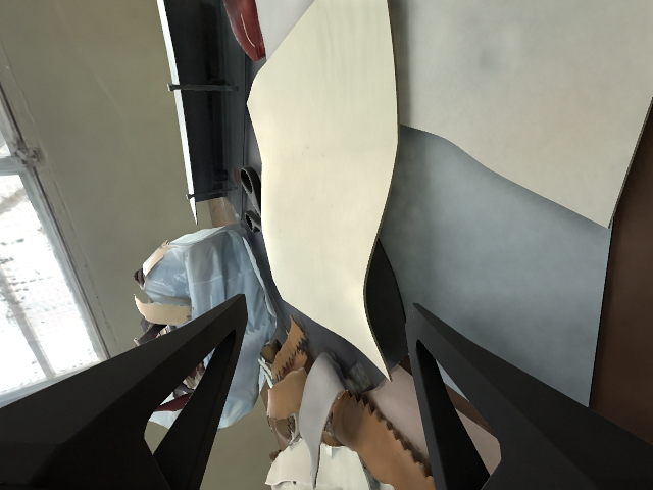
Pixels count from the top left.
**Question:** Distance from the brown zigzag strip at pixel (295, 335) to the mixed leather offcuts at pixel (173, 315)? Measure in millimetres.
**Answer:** approx 147 mm

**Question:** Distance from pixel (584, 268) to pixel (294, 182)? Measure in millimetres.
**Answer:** approx 161 mm

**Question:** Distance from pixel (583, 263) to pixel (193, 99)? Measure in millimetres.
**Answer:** approx 386 mm

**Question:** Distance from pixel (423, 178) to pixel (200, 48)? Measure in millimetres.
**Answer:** approx 311 mm

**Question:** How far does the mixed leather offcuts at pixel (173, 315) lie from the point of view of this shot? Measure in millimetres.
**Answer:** Maybe 313 mm.

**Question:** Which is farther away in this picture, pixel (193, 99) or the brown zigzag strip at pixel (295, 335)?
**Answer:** The farther one is pixel (193, 99).

